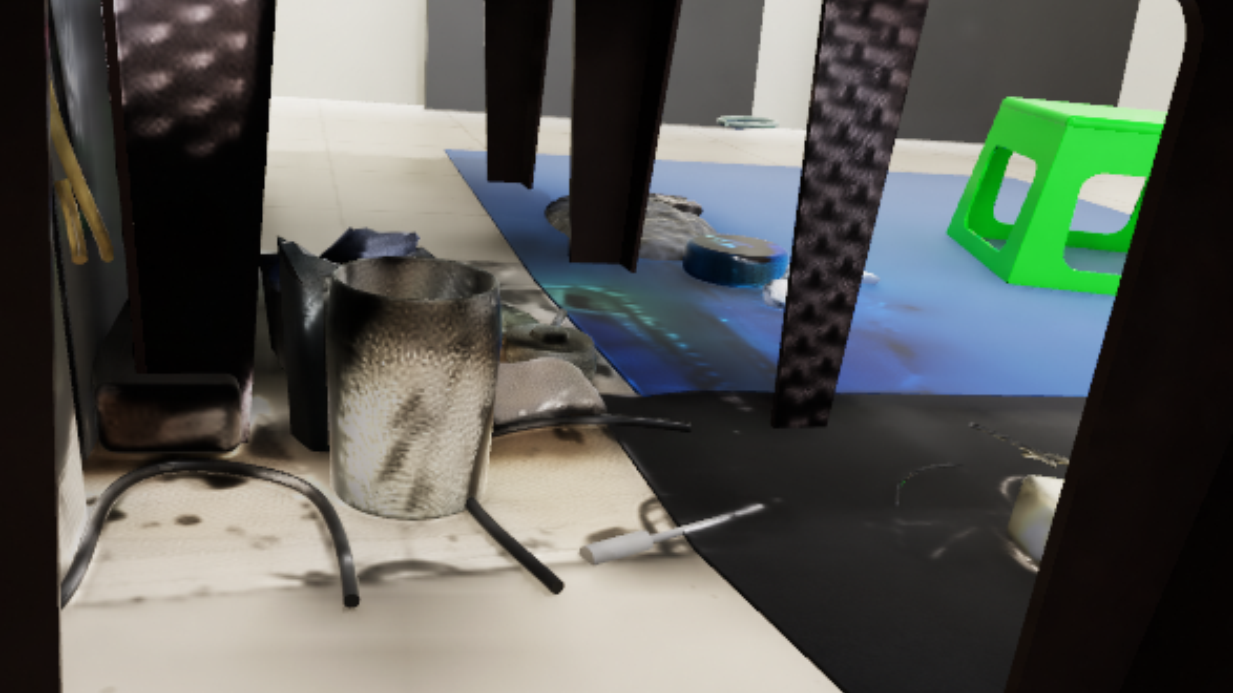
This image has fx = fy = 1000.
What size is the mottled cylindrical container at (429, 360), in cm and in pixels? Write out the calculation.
True size ≈ 15.9 cm
Edges: (413, 256), (413, 520)
Apparent size = 520 − 256 = 264 px
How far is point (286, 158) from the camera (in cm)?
163.0
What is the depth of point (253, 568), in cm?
51.4
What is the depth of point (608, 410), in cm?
73.9
